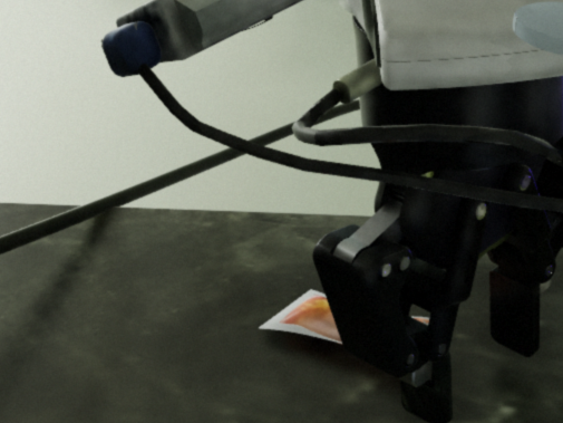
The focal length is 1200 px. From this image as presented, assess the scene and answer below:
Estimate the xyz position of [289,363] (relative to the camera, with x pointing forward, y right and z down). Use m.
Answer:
(0.545, 0.004, 0.069)

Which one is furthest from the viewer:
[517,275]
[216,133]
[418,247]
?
[517,275]

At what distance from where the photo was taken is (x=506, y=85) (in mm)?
396

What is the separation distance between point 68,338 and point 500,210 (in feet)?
0.753

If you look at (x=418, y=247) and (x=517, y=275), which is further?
(x=517, y=275)

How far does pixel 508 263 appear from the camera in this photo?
503mm

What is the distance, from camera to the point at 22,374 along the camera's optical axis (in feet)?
1.831

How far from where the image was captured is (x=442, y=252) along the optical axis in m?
0.443

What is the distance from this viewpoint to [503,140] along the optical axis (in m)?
0.346

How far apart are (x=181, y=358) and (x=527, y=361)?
157mm

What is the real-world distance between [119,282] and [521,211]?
0.771 ft

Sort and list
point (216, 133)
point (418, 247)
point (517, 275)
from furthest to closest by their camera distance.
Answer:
point (517, 275) > point (418, 247) > point (216, 133)

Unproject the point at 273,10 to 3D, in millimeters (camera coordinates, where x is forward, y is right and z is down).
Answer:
(436, -3, -73)

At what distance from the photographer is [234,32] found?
1.425ft

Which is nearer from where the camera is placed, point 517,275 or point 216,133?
point 216,133

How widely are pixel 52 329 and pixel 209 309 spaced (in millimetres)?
78

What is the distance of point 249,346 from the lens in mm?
558

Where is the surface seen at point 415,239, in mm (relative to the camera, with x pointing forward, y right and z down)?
(433, 48, 10)

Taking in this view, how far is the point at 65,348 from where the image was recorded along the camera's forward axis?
22.49 inches

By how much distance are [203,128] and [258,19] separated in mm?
54

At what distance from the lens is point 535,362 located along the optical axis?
20.80 inches

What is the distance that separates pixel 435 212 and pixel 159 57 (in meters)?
0.112
